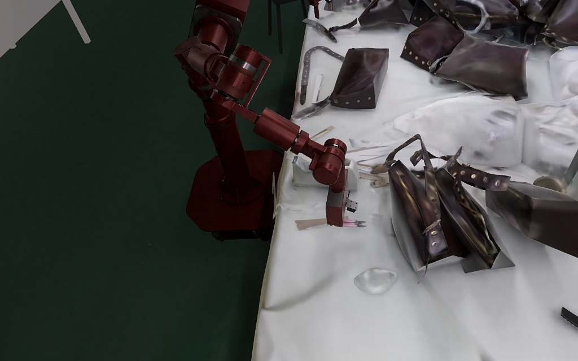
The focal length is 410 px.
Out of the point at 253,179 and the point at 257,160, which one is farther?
the point at 257,160

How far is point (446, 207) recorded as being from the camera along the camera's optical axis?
1.112 metres

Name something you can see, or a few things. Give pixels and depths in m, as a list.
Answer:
- dark brown bag [491,61]: 1.579 m
- studded bag [550,220]: 0.963 m
- short grey strap [314,108]: 1.670 m

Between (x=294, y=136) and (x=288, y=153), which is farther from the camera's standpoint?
(x=288, y=153)

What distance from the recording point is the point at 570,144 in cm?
128.8

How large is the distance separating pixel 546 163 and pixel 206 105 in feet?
4.189

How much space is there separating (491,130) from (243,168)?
1.133 metres

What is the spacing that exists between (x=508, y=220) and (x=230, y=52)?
1.010 metres

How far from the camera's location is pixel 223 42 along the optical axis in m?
1.313

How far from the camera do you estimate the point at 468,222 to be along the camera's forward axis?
42.05 inches

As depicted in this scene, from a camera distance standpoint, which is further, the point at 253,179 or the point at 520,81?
the point at 253,179

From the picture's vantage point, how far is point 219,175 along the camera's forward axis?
2.287m

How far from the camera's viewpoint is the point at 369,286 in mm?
1129

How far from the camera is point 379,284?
3.692 feet

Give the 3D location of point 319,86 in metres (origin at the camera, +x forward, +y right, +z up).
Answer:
(1.804, 0.132, 0.412)

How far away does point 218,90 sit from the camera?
3.043 feet

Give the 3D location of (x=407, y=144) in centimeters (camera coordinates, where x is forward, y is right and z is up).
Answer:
(131.2, 37.5, 11.4)

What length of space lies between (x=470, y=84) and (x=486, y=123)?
0.316 m
